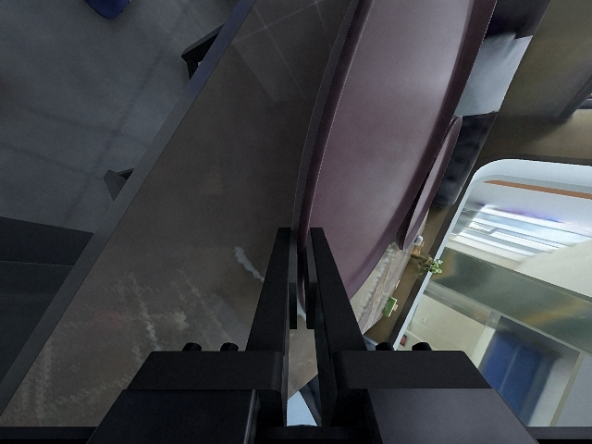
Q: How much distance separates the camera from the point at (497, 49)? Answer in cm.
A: 80.4
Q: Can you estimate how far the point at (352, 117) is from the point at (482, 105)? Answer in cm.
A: 146.3
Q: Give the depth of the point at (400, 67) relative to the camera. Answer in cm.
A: 11.5
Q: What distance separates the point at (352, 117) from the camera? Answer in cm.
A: 9.7
